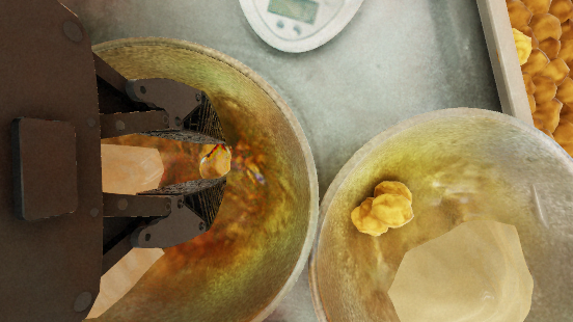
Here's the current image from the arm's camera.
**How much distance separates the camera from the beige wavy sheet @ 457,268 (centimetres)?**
15.8 centimetres

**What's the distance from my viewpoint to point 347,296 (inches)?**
8.1 inches

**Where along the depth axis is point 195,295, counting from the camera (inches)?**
8.1 inches

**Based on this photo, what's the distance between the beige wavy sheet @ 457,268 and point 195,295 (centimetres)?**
18.9 centimetres

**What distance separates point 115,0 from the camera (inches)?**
9.4 inches

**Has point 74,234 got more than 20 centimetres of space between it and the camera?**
nope

